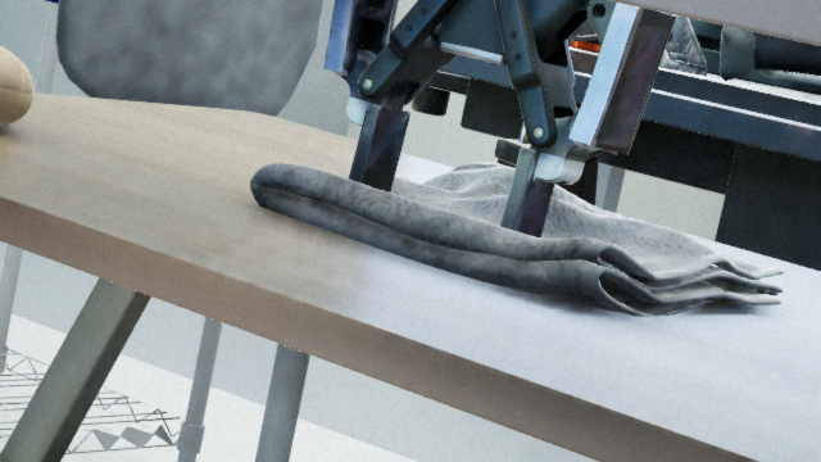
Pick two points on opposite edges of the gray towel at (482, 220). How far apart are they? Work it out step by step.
Actual span ~ 20.8 cm
Edges: (282, 163), (775, 304)
Apparent span = sqrt((775 - 282)**2 + (304 - 163)**2) = 513 px
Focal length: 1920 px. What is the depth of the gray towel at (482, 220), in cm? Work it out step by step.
Distance = focal length * actual span / apparent span = 1920 * 20.8 / 513 = 77.8 cm
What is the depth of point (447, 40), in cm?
76.3
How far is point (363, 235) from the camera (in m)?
0.745
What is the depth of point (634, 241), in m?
0.769
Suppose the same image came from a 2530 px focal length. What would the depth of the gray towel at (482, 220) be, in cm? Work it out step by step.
Distance = focal length * actual span / apparent span = 2530 * 20.8 / 513 = 102.6 cm
